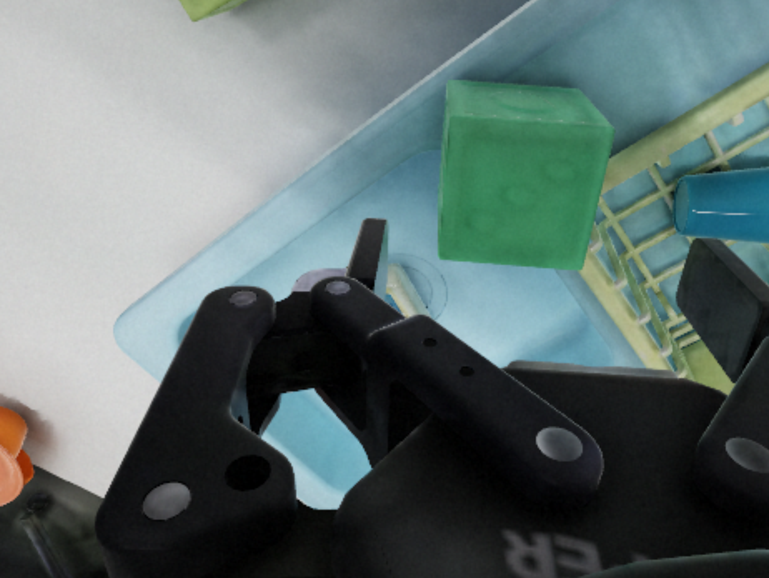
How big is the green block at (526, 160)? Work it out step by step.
True size ~ 7.4 cm
Opposite edges: (518, 266), (532, 85)
Size in the image = sqrt((532 - 518)**2 + (266 - 85)**2) = 182 px
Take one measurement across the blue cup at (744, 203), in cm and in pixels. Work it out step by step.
True size ~ 3.5 cm
Opposite edges: (744, 170), (744, 241)
Size in the image = 241 - 170 = 71 px
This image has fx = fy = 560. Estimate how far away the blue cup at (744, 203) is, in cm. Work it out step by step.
Depth = focal length * true size / size in the image = 560 * 3.5 / 71 = 27.6 cm
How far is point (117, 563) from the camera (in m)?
0.07
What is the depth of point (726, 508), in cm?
7.3
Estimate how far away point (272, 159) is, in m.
0.35
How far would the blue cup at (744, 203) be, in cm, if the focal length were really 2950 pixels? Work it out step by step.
Depth = focal length * true size / size in the image = 2950 * 3.5 / 71 = 145.4 cm
